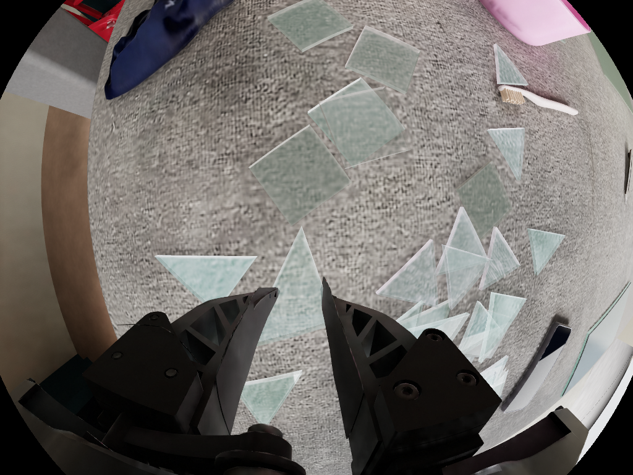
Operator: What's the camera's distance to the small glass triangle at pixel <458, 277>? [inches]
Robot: About 6.4in from the camera.
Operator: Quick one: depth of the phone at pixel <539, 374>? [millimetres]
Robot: I'd say 197mm.
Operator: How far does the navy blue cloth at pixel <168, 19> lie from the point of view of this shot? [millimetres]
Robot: That's 104mm.
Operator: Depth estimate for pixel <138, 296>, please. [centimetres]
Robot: About 16.4cm.
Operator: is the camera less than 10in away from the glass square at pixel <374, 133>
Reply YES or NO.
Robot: YES
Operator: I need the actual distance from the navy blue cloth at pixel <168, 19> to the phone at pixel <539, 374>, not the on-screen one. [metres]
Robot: Close to 0.590m.
